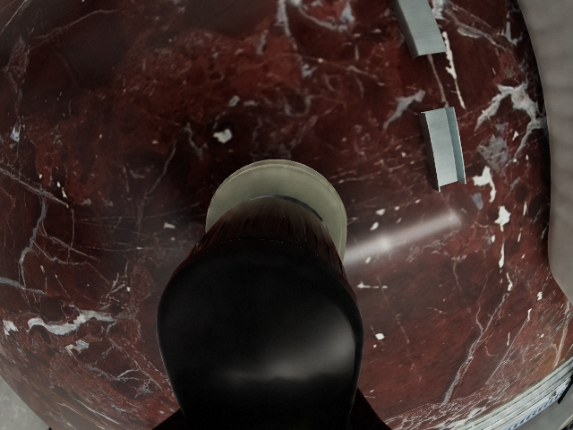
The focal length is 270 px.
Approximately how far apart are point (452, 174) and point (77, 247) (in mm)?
174

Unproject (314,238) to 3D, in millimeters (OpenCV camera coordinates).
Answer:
(4, 3, 35)

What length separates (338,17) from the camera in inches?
3.01

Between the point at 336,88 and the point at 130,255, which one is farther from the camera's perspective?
the point at 130,255

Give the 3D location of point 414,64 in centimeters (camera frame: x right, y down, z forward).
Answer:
(4.7, -5.5, 8.1)

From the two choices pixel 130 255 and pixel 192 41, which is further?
pixel 130 255

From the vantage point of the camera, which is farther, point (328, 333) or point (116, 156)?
point (116, 156)

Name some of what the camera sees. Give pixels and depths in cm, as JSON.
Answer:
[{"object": "grey staples", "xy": [448, 135], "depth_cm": 8.7}, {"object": "short staples", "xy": [415, 25], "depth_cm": 7.0}]

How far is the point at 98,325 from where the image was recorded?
122 millimetres

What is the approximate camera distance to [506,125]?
8.5 cm

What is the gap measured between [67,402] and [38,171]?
25.2cm

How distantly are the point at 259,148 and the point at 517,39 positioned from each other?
130 mm

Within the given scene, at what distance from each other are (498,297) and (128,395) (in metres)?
0.25

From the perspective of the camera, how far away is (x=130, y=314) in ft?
0.39

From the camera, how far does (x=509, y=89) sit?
0.263 ft

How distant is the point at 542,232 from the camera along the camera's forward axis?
10.0cm

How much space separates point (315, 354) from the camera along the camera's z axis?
0.03 m

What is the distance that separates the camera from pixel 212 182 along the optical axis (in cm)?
9.6
